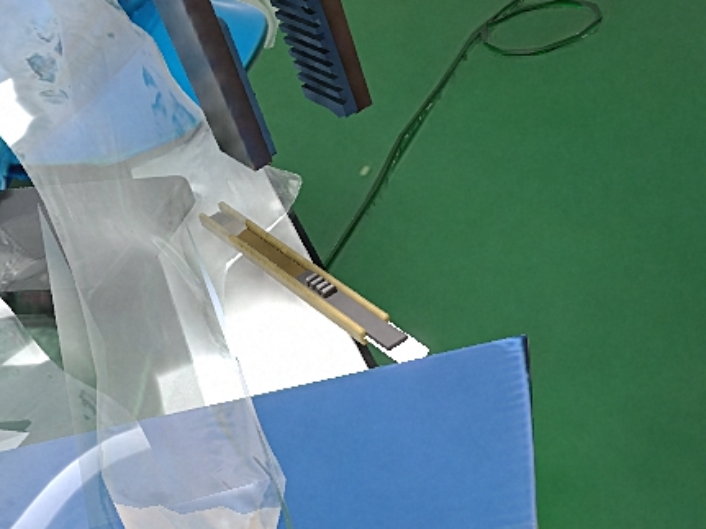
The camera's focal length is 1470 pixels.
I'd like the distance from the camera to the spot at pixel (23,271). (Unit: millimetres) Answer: 504
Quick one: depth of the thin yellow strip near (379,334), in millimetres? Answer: 417
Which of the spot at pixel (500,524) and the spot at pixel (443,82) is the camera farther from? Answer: spot at pixel (443,82)
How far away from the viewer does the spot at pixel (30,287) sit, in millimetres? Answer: 492
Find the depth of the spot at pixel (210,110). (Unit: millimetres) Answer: 406
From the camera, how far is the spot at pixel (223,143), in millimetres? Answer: 412
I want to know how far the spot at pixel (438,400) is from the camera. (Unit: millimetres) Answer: 377
